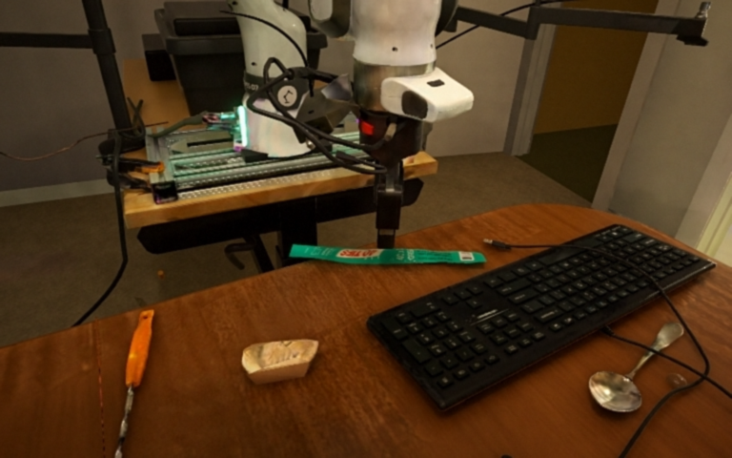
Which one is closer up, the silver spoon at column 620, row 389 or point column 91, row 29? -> The silver spoon at column 620, row 389.
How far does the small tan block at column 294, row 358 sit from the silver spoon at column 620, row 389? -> Approx. 0.32 m.
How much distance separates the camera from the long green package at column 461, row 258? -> Approx. 0.61 m.
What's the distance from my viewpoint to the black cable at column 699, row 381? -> Approx. 0.45 m.
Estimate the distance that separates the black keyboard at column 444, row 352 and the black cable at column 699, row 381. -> Approx. 0.25 m.
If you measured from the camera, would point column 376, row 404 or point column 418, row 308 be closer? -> Point column 376, row 404.
